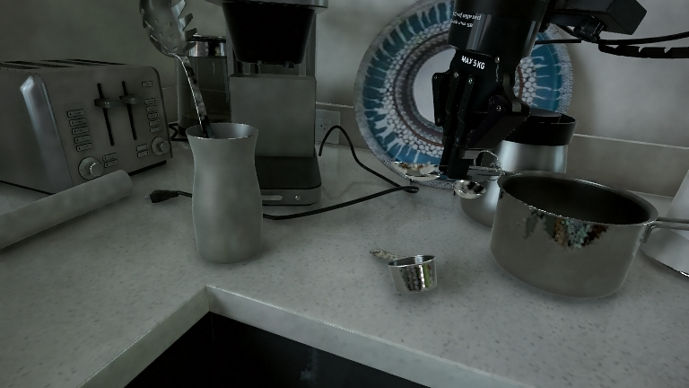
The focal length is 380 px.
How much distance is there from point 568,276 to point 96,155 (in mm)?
715

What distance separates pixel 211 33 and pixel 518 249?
979 millimetres

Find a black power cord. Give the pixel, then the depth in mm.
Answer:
[363, 199], 592 mm

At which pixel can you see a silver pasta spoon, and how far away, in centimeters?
(165,13), 48.2 centimeters

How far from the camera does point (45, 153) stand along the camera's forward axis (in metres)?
0.58

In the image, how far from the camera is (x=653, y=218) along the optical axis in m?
0.41

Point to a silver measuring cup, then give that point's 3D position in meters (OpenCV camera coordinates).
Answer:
(423,277), at (0.084, 0.088, 0.406)

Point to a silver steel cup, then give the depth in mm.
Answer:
(228,172), 432 mm

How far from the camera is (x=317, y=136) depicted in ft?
3.34

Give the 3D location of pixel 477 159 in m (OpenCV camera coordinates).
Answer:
(0.192, -0.050, 0.551)

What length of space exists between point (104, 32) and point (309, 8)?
25.64 inches

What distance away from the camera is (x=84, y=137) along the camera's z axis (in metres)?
0.62

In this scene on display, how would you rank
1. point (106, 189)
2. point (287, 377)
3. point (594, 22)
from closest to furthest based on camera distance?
point (594, 22)
point (287, 377)
point (106, 189)

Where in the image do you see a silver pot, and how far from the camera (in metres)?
[561, 217], 0.408 metres

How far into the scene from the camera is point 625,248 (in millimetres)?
410

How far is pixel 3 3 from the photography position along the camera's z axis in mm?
729

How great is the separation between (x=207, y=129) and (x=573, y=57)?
2.411 ft

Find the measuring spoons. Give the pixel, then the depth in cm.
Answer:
[466,186], 37.8 cm

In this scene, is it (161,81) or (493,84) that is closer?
(493,84)

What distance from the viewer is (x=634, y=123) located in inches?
30.69

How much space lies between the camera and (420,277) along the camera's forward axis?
15.96 inches

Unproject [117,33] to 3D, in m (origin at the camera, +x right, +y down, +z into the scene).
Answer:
(-0.566, -0.400, 0.954)

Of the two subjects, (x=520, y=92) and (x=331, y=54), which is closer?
(x=520, y=92)
